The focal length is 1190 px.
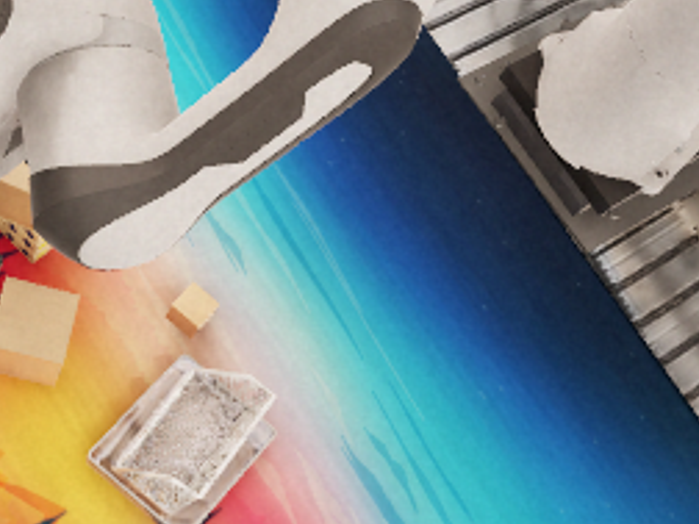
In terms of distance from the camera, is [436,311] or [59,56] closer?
[59,56]

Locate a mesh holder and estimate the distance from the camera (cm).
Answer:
(162, 494), 90.6 cm

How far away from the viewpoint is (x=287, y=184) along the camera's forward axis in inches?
43.26

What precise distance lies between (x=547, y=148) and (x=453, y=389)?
270 millimetres

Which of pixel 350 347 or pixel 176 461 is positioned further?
pixel 350 347

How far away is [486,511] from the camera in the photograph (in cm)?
103.7

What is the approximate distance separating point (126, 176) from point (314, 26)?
13.5cm

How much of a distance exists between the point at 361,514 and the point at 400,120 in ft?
1.288

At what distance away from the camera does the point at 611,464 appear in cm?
109.8

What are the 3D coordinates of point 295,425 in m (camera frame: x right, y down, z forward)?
(-0.046, 0.139, 1.007)

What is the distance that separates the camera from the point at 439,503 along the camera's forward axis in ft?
3.363

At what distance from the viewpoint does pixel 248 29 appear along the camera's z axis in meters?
1.153

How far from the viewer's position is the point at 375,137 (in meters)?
1.153

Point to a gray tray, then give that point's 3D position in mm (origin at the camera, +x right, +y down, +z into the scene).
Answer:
(264, 431), at (-70, 140, 980)

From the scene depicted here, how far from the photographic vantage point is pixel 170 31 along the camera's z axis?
112.1cm

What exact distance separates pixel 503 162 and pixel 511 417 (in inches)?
10.33

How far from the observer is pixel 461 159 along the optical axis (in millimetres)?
1177

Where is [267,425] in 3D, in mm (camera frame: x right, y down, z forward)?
(-68, 136, 982)

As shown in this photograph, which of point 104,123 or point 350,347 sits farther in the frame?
point 350,347
